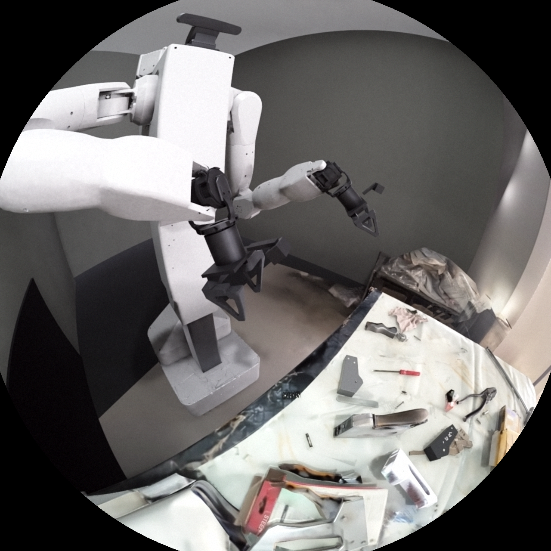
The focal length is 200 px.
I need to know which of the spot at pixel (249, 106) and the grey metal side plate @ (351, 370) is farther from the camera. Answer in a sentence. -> From the camera's viewpoint, the farther of the spot at pixel (249, 106) and the grey metal side plate @ (351, 370) is the spot at pixel (249, 106).
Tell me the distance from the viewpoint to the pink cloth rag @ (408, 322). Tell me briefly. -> The depth of the pink cloth rag @ (408, 322) is 20.9 inches.
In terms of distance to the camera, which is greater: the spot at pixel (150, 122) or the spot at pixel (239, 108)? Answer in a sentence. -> In this photo, of the spot at pixel (150, 122) and the spot at pixel (239, 108), the more distant one is the spot at pixel (239, 108).
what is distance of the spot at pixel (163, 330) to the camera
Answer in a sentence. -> Seen from the camera, the spot at pixel (163, 330) lies at a depth of 36.2 inches.
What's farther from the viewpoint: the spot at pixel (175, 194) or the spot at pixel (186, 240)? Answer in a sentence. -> Between the spot at pixel (175, 194) and the spot at pixel (186, 240), the more distant from the lens is the spot at pixel (186, 240).
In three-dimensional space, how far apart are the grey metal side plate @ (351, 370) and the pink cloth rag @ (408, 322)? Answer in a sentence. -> From the grey metal side plate @ (351, 370) to the pink cloth rag @ (408, 322) it is 12.0 inches.
